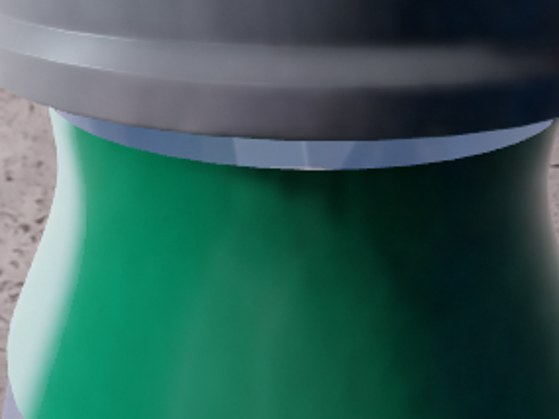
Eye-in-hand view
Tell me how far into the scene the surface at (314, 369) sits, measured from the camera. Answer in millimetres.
26

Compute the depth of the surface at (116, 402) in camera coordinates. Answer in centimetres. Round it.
3

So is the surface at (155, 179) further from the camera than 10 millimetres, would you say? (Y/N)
Y

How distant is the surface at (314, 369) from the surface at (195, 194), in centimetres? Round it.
1

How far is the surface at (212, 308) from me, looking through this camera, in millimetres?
26

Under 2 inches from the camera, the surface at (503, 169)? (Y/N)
Y

